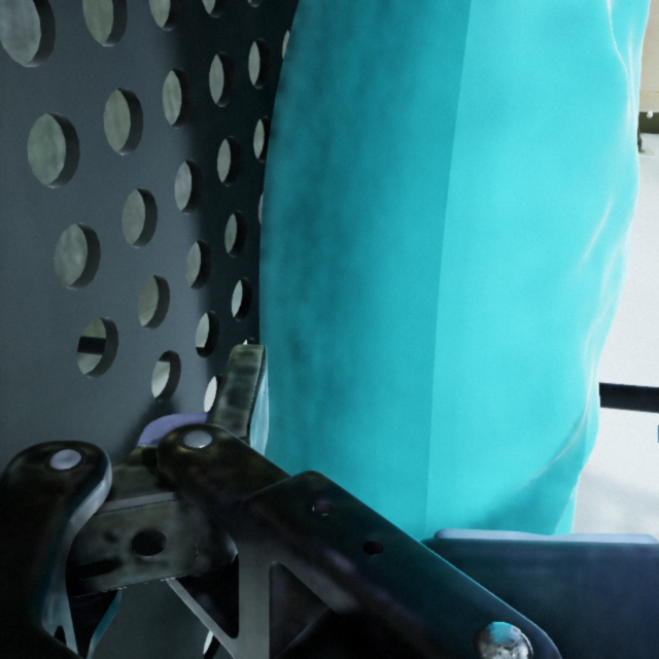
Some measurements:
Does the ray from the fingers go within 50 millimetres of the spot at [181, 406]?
no
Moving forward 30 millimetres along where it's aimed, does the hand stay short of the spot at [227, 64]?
yes
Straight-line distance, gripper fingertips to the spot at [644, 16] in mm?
~82 millimetres
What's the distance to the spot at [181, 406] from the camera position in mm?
~197 millimetres
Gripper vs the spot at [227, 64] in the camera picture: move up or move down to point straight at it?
up
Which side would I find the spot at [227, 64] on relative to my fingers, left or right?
left
